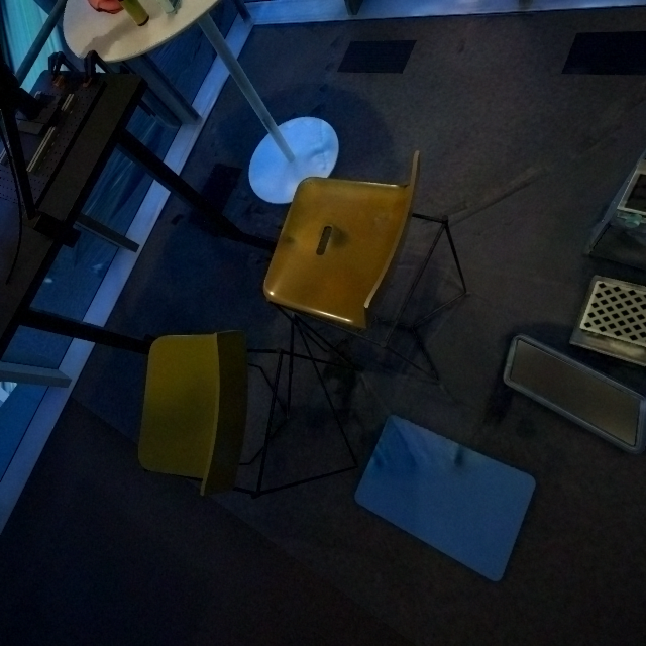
**Question:** What's the z-distance of the orange-yellow chair at (381, 225) from the camera?
**Answer:** ~105 cm.

**Question:** what is distance of the shallow square container at (581, 340) to the camera
**Answer:** ~139 cm.

**Question:** Depth to point (207, 475), please.
**Answer:** ~81 cm.

**Question:** The blue lid at (430, 471) is how far from the camera?
**Answer:** ~145 cm.

